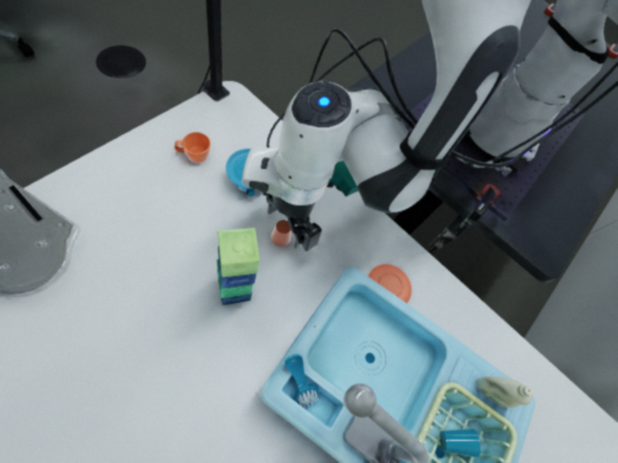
<question>Looking at this photo, is the orange cup located at (281, 231) farther from the camera than the grey toy faucet located at (380, 444)?
A) No
B) Yes</question>
<answer>B)</answer>
<question>Any idea how far the orange cup located at (281, 231) is from the yellow green dish rack located at (422, 432)?
A) 41 centimetres
B) 78 centimetres
C) 147 centimetres</question>
<answer>A)</answer>
<question>Compute the depth of the blue block located at (225, 281) in camera coordinates.
A) 39 centimetres
B) 58 centimetres</question>
<answer>B)</answer>
